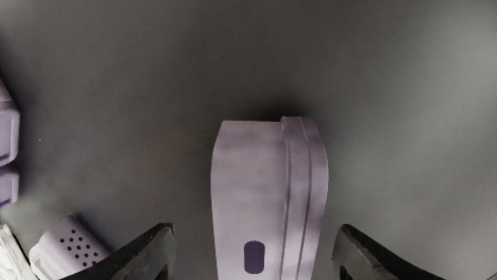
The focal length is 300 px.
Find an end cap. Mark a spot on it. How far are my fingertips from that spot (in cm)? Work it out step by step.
Where the fingertips would meet: at (254, 241), depth ≈ 9.3 cm
End cap: at (279, 247), depth ≈ 8.8 cm
Forward = object depth - fingertip depth = 8.8 - 9.3 = -0.5 cm
Right of the fingertips ≈ 0.8 cm
Down from the fingertips ≈ 0.0 cm
Total distance = √(forward² + right² + down²) = √((-0.5)² + 0.8² + 0.0²) = 0.9 cm
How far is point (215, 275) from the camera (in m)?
0.173
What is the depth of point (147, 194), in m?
0.166
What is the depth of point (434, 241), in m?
0.114
